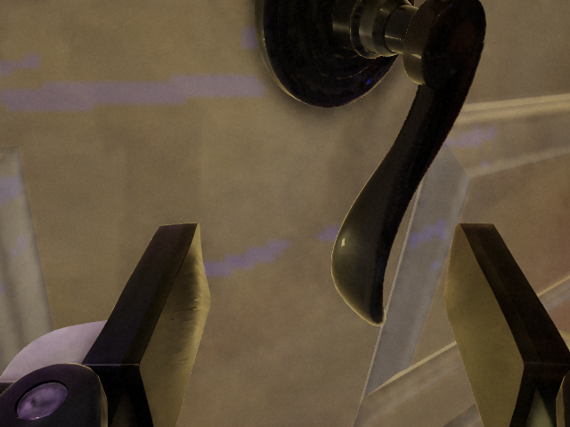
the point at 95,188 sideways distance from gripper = 7 centimetres left
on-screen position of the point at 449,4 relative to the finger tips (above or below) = above
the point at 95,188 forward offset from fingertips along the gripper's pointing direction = 4 centimetres
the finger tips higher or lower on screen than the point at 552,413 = higher
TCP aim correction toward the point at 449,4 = 3 centimetres right; 5 centimetres up
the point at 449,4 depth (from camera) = 12 centimetres
